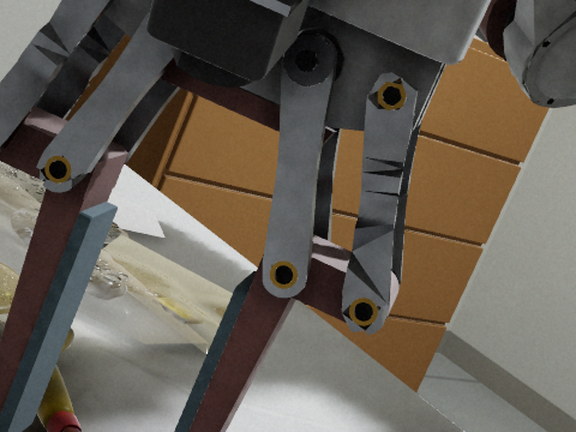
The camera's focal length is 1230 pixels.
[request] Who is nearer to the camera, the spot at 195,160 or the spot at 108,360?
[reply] The spot at 108,360
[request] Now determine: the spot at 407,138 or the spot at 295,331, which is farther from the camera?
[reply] The spot at 295,331
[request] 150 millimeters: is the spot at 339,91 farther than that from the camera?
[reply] Yes
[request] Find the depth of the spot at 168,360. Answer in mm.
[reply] Roughly 413 millimeters
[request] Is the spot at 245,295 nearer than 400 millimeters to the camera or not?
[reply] Yes
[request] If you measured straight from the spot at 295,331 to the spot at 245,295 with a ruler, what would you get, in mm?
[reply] Roughly 238 millimeters
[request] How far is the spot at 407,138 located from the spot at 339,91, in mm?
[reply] Roughly 18 millimeters
